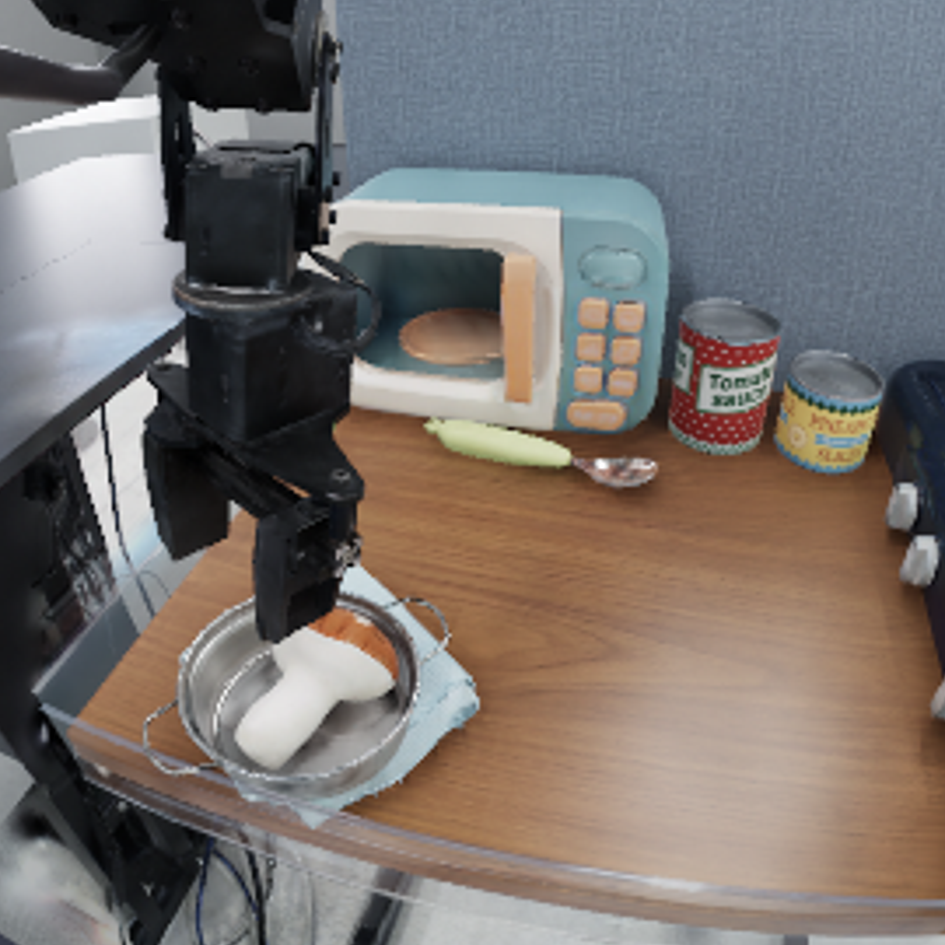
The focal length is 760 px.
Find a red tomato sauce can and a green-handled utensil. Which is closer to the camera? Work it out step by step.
Red tomato sauce can: at (726, 365), depth ≈ 43.7 cm
Green-handled utensil: at (456, 432), depth ≈ 48.2 cm
Compare the depths: 43.7 < 48.2
Closer to the camera: red tomato sauce can
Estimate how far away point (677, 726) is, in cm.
29.5
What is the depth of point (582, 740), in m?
0.294
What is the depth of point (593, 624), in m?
0.353
